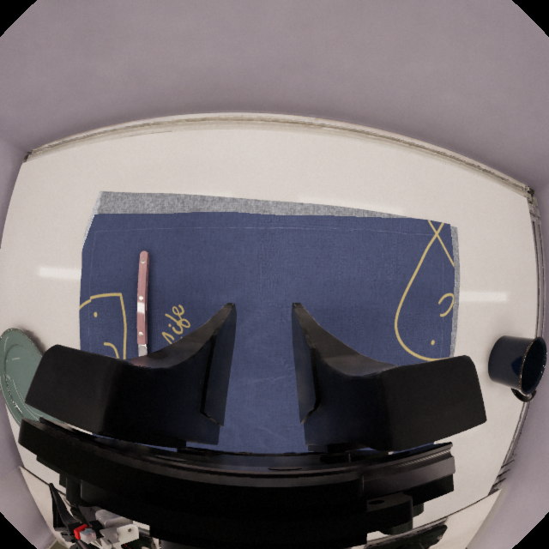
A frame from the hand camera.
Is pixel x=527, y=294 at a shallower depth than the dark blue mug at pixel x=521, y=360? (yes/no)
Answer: No.
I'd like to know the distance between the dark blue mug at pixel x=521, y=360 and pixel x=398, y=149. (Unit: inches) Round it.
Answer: 15 in.
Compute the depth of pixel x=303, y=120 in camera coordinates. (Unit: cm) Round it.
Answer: 33 cm.
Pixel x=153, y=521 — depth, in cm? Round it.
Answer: 2 cm.
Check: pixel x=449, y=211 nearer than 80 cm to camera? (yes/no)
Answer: Yes.
